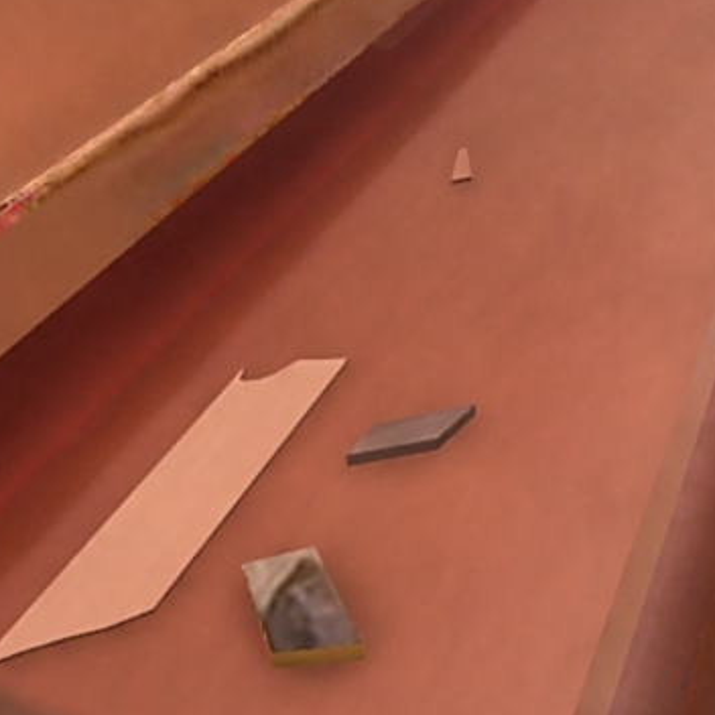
What's the depth of the spot at pixel (141, 90) in this frame? Round it.
27 centimetres.
What's the depth of the small mottled chip at (321, 624) in this frame? Round it.
16 centimetres.
What's the depth of the spot at pixel (590, 323) in this frame? Round it.
23 centimetres.
What's the depth of the spot at pixel (632, 478) in this frame? Round it.
19 centimetres.
What's the depth of the spot at pixel (3, 512) in this frame? Round it.
19 centimetres.
What's the depth of the spot at pixel (405, 330) in this frame? Round it.
23 centimetres.
